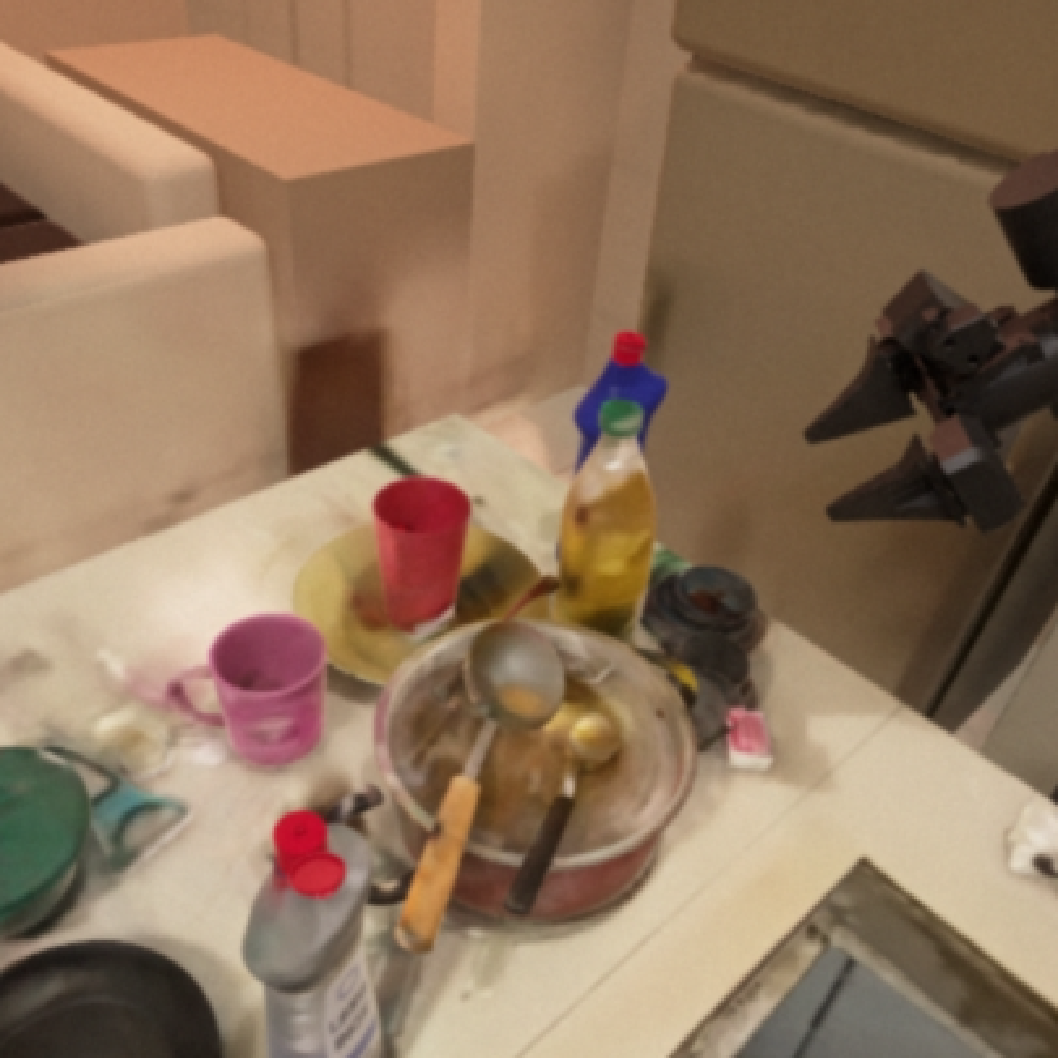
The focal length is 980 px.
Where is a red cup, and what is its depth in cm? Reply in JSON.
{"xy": [416, 586], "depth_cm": 83.3}
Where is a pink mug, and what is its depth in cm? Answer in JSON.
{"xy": [286, 727], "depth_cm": 72.9}
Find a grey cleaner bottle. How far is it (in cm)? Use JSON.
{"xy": [317, 1051], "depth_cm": 51.8}
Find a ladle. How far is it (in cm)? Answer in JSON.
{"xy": [510, 696], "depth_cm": 73.1}
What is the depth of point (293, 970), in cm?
45.8
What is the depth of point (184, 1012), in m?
0.60
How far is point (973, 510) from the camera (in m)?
0.55
